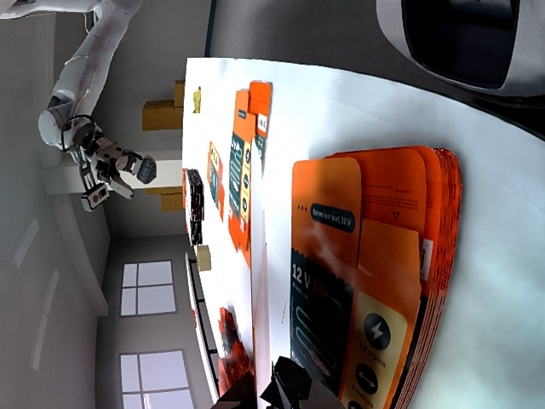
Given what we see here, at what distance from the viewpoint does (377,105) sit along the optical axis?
15.0 centimetres

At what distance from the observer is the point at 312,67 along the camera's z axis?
0.22m

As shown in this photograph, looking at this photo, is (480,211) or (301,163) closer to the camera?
(480,211)

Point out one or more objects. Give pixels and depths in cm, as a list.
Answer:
- flat orange box [255,371]: 8.7 cm

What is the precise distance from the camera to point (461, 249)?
10.3 cm

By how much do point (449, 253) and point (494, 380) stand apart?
0.07 m

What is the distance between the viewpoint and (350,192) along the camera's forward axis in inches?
6.14

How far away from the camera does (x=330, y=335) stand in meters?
0.18

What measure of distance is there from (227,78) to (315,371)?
571 millimetres

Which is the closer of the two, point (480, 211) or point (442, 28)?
point (480, 211)

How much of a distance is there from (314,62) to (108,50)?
130.2 centimetres

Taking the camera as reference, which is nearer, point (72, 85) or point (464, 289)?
point (464, 289)

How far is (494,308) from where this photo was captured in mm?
82

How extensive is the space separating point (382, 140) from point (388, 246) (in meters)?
0.07

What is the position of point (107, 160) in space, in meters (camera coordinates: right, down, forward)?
(-0.304, -0.081, 0.410)

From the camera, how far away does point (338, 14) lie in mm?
1142

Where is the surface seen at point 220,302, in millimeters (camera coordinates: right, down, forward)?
(-176, 330, 821)

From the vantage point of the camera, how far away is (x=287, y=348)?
1.023ft
